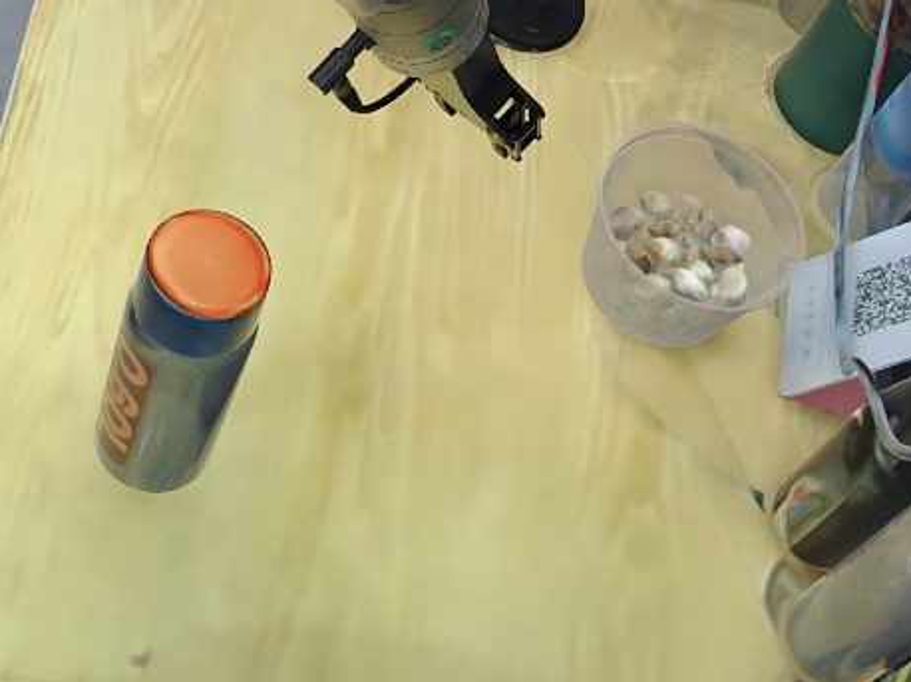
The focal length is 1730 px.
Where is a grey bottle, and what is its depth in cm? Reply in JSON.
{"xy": [172, 416], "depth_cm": 88.6}
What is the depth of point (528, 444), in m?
1.057
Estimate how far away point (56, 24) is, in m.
1.111
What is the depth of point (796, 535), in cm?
105.6
